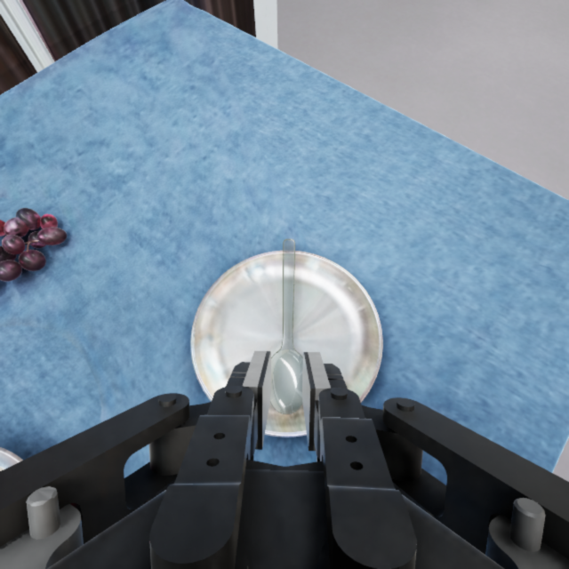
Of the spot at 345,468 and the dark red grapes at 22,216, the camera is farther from the dark red grapes at 22,216.
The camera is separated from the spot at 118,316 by 29 cm.
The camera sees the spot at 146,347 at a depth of 28 cm.
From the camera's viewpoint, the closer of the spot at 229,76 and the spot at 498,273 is the spot at 498,273.
